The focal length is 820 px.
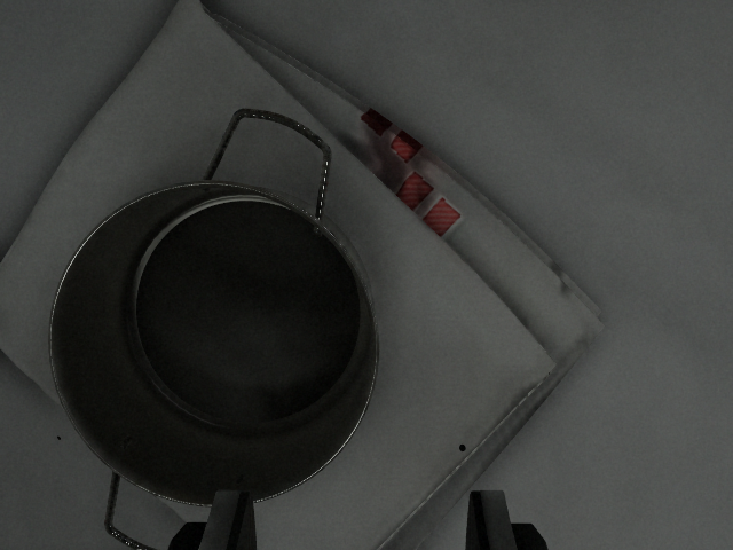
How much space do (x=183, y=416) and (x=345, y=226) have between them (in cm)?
8.9

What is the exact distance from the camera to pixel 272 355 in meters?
0.29

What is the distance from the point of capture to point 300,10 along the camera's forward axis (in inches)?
11.49

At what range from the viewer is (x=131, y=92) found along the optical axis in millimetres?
278

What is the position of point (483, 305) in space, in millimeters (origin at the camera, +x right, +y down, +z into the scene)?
(41, 11, 287)

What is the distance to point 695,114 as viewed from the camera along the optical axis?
0.29 m

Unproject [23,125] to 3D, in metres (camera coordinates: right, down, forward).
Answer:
(-0.124, -0.054, 0.297)

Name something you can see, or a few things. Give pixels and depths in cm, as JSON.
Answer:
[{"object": "steel pot", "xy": [211, 317], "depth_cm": 29.0}]

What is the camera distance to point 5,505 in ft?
1.02

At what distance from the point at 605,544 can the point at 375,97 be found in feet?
0.62

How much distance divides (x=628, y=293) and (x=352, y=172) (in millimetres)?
112

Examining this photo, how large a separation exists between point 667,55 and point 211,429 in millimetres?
211

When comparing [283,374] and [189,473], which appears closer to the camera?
[189,473]

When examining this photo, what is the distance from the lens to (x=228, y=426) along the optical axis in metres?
0.29

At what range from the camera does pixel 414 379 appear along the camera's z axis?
0.951ft

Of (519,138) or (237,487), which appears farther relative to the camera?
(519,138)

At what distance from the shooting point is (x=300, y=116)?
0.911 feet
